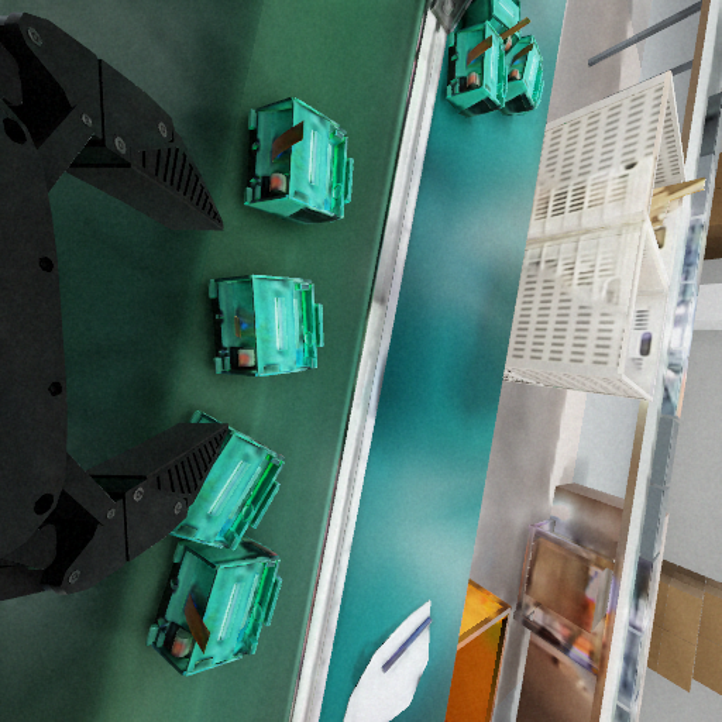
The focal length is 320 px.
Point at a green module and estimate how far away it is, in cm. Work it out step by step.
Pixel: (248, 306)
Opposite edges: (213, 325), (322, 325)
Span in pixels = 322 - 213 = 109 px
Actual span ≈ 8.4 cm
Depth = focal length · actual span / span in pixels = 320 · 8.4 / 109 = 24.7 cm
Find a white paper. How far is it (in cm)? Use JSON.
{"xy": [385, 690], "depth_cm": 42.3}
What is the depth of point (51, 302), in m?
0.063
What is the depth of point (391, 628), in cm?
42.3
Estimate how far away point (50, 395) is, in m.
0.063
